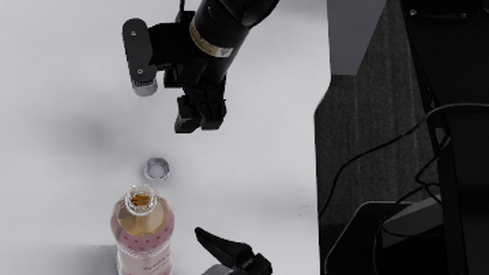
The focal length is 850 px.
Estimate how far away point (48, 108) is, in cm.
108.0
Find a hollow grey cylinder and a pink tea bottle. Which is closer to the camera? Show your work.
Hollow grey cylinder: at (160, 165), depth: about 105.8 cm
Pink tea bottle: at (151, 264), depth: about 90.3 cm
Comparison: 90.3 < 105.8
Closer to the camera: pink tea bottle
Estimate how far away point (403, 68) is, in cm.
204.0
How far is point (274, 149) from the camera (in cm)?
108.7
